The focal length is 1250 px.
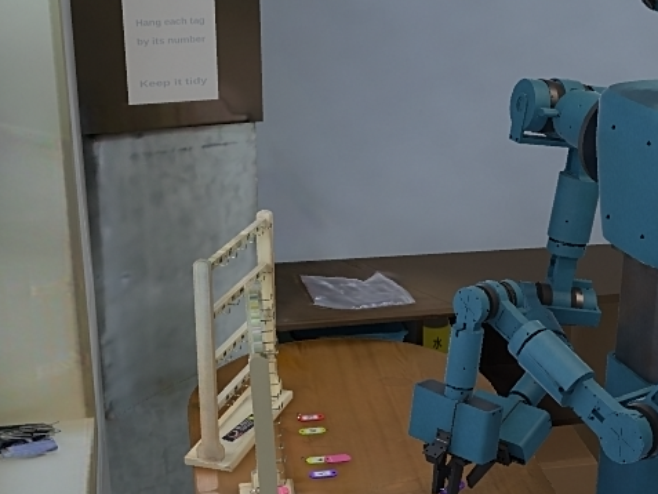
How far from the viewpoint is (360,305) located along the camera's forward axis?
8.906 ft

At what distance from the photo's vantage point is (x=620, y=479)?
2.073 meters

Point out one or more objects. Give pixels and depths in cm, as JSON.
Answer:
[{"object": "plastic bag", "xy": [319, 290], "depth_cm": 278.6}, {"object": "wooden hook rack", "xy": [235, 450], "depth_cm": 222.2}]

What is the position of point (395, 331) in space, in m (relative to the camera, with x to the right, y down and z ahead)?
(0.151, 0.194, 2.852)

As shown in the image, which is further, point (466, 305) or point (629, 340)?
point (629, 340)

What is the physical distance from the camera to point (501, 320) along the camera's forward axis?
184.1 centimetres

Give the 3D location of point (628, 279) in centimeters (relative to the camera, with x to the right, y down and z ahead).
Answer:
(48.3, 5.2, 199.4)

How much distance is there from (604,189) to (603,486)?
534 mm

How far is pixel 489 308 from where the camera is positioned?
1.821m

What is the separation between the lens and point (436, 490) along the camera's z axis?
1910 mm

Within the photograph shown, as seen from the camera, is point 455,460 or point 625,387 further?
point 625,387

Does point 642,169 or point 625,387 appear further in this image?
point 625,387

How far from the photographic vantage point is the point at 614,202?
1.940 metres

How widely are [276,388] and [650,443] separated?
3.009ft

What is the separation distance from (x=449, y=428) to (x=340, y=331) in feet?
3.582

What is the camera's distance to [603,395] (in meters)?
1.728

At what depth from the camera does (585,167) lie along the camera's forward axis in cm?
205.6

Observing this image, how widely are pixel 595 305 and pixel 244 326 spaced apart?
2.192 ft
